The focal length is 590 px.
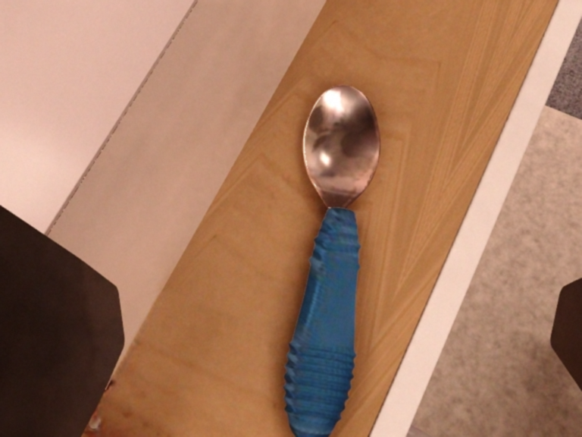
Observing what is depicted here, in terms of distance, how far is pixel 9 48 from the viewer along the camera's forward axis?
151 mm

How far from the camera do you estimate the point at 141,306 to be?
21.9cm

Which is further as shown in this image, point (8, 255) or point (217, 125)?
point (217, 125)

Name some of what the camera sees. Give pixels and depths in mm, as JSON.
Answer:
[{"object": "spoon", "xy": [330, 365], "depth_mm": 206}]

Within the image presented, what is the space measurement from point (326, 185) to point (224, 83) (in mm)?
62

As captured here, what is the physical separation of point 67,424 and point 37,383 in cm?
1.2

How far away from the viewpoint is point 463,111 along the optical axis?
0.252 meters

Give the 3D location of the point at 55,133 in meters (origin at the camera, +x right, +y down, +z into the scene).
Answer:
(-0.057, -0.021, 0.143)

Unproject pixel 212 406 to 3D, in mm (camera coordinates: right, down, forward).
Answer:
(-29, 70, 219)

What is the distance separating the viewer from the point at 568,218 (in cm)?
70.0

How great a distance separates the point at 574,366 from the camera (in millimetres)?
94

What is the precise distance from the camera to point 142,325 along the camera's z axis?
229 mm

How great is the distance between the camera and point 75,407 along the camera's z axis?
81 millimetres

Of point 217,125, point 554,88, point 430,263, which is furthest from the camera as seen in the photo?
point 554,88

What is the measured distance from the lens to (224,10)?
0.174 m

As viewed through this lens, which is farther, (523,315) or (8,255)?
(523,315)

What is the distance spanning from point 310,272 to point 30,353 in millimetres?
152

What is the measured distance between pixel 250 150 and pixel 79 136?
0.113 metres
